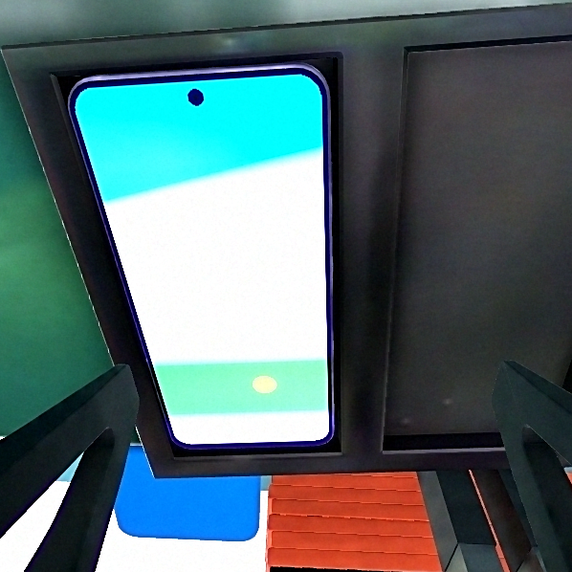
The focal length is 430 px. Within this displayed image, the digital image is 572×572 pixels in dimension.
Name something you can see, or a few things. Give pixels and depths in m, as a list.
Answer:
- phone [227, 271]: 0.149 m

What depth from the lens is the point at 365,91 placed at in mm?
118

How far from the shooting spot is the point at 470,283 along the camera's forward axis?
16.3 cm

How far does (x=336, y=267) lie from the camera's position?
160 millimetres

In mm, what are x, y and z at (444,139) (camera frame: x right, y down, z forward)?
(51, -47, 133)

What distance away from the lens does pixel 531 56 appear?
0.391ft

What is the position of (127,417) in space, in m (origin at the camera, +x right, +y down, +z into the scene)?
(-0.039, 0.032, 0.108)

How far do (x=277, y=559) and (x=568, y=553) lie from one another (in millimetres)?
1315

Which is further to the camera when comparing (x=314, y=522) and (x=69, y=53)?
(x=314, y=522)

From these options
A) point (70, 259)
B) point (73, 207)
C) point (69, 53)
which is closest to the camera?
point (69, 53)

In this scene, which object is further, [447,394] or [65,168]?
[447,394]

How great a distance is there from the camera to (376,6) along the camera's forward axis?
4.79 inches

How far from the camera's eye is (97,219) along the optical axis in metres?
0.142

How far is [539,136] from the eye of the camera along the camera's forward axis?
0.432ft

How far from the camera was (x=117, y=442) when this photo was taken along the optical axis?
10.2cm

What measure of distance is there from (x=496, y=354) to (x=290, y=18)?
0.152 m

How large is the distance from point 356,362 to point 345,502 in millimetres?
1332

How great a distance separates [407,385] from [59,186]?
0.159m
